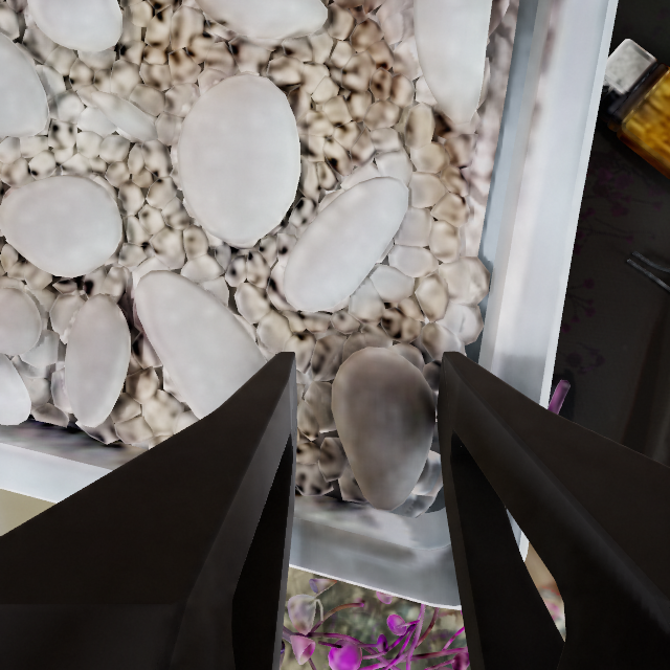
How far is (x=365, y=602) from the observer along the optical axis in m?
0.25

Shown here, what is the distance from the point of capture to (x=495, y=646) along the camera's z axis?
9.3cm

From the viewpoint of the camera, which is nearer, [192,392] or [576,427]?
[576,427]

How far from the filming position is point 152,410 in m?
0.14

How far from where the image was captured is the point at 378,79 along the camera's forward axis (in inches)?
5.11

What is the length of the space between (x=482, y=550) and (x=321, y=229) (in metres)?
0.06

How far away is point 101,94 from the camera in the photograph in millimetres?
138

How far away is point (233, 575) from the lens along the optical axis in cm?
6.2

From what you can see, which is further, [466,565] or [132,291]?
[132,291]

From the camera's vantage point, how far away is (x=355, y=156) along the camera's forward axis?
0.13 meters

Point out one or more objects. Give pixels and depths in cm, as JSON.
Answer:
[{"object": "grey-brown pebble", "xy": [391, 443], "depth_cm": 12.3}, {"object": "single white pebble", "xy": [329, 246], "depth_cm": 12.7}]

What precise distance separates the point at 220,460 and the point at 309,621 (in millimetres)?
188

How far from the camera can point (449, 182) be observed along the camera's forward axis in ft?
0.42

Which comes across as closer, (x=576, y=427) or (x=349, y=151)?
(x=576, y=427)

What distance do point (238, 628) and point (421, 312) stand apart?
64mm

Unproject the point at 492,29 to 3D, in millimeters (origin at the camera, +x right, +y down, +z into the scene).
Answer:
(29, -56, 127)

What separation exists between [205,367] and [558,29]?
0.09 m

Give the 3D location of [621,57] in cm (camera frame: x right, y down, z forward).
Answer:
(9.0, -8.8, 21.8)
